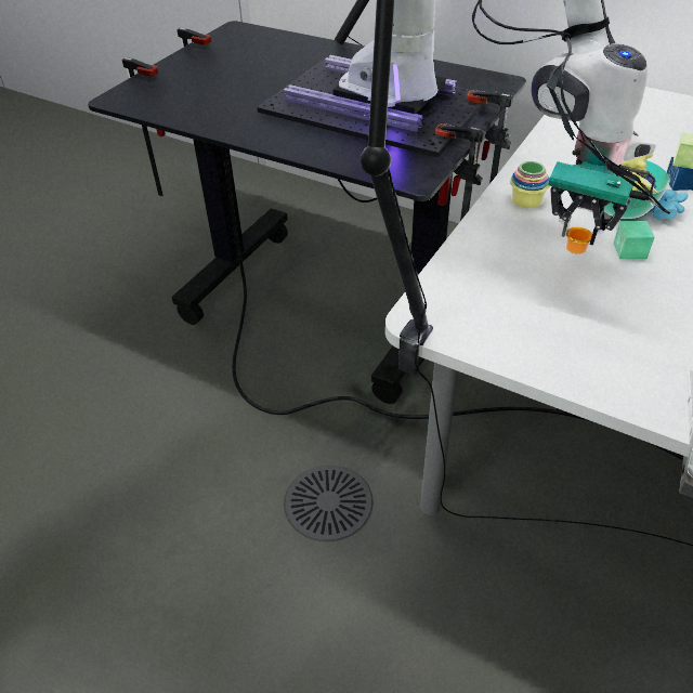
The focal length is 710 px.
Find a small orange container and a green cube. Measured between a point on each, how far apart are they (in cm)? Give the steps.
Small orange container: at (577, 239), depth ~ 137.6 cm
Green cube: at (635, 246), depth ~ 137.3 cm
Gap across the image ~ 11.1 cm
Depth gap = 137.6 - 137.3 = 0.3 cm
Straight-line distance = sqrt(gap across the image**2 + depth gap**2) = sqrt(11.1**2 + 0.3**2) = 11.1 cm
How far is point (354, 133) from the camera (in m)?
1.546
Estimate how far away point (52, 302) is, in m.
2.277
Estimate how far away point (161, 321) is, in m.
2.204
